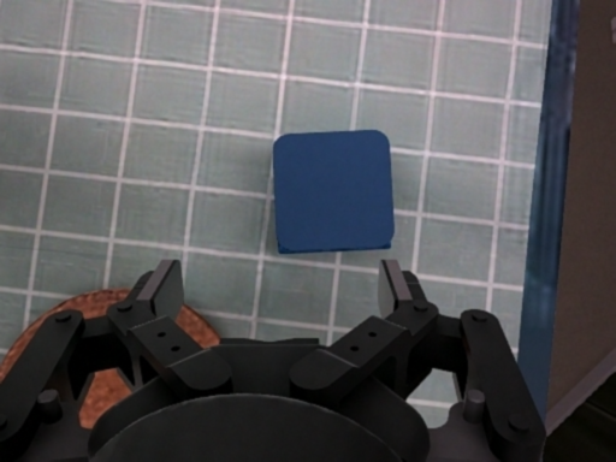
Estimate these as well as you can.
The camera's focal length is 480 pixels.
<question>In this image, is the blue box less than 0.1 m from the tips of the fingers? True or false?</question>
<answer>True.</answer>
<question>State the lateral offset of the surface at [472, 203] with respect to the gripper tips. Give it in meters. A rough figure will do.</question>
<answer>0.12 m right.</answer>
<question>What is the lateral distance, with direction, from the gripper tips to the surface at [48, 1], in meters? A rough figure will do.</question>
<answer>0.16 m left.</answer>
<question>Do you need to move left to be aligned with the surface at [532, 215]? True or false?</question>
<answer>False.</answer>
<question>Determine the axial distance between the fingertips and the surface at [472, 203]. Give it in meters. A rough figure will do.</question>
<answer>0.10 m.</answer>
